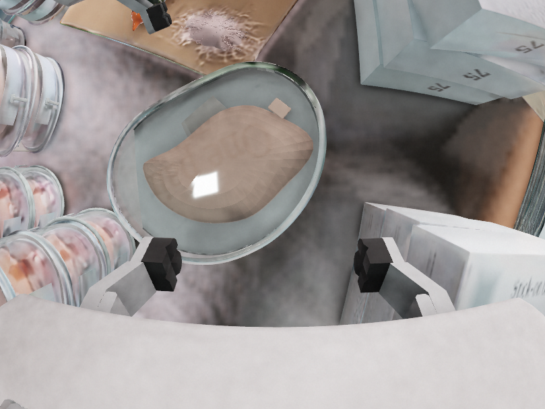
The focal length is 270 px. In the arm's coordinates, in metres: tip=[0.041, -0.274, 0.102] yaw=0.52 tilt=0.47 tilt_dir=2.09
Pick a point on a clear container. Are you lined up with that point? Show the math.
Clear container: pixel (232, 143)
Where the gripper would land: (270, 221)
Offset right in the picture ~ -0.024 m
Offset up in the picture ~ 0.051 m
Picture right, in the arm's axes = (cos(yaw), sin(yaw)) = (cos(0.52), sin(0.52)) = (0.868, 0.497)
Picture up, in the arm's axes = (-sin(yaw), cos(yaw)) = (-0.497, 0.868)
Move = offset right * picture right + offset up * picture up = -0.024 * (0.868, 0.497) + 0.051 * (-0.497, 0.868) = (-0.046, 0.032) m
New position = tip + move = (0.041, -0.274) + (-0.046, 0.032) = (-0.005, -0.242) m
Length of the move = sqrt((-0.046)**2 + 0.032**2) = 0.056 m
Lined up (within 0.02 m)? 0.056 >= 0.02, so no
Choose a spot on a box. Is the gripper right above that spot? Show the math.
Box: pixel (397, 3)
Where the gripper would land: (270, 221)
Offset right in the picture ~ 0.104 m
Offset up in the picture ~ 0.177 m
Picture right, in the arm's axes = (cos(yaw), sin(yaw)) = (cos(0.52), sin(0.52)) = (0.868, 0.497)
Picture up, in the arm's axes = (-sin(yaw), cos(yaw)) = (-0.497, 0.868)
Move = offset right * picture right + offset up * picture up = 0.104 * (0.868, 0.497) + 0.177 * (-0.497, 0.868) = (0.002, 0.205) m
New position = tip + move = (0.041, -0.274) + (0.002, 0.205) = (0.043, -0.069) m
Length of the move = sqrt(0.002**2 + 0.205**2) = 0.205 m
Lined up (within 0.02 m)? 0.205 >= 0.02, so no
